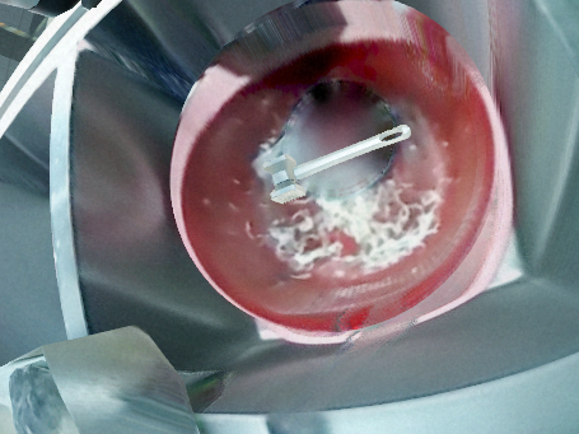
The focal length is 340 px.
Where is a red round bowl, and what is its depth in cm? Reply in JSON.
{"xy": [396, 195], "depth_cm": 49.2}
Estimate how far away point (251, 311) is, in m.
0.401
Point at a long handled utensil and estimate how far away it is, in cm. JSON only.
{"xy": [286, 190], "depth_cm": 50.7}
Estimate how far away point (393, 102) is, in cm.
50.4
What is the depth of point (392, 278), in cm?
42.8
